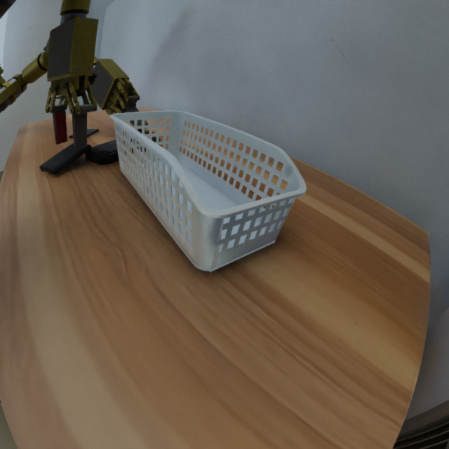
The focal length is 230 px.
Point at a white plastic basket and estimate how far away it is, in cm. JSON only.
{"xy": [216, 219], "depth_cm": 14.9}
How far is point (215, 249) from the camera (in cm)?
16.8
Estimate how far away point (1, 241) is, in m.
0.157
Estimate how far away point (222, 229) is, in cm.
15.7
